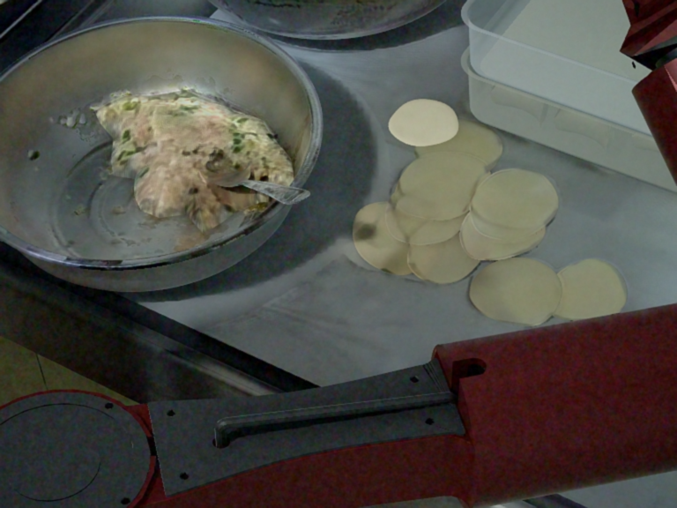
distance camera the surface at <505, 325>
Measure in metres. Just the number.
1.14
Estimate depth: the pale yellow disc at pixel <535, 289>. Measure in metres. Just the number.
1.16
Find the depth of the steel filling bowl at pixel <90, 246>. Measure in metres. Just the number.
1.21
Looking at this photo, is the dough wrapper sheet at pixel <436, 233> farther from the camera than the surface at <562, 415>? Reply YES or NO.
YES.
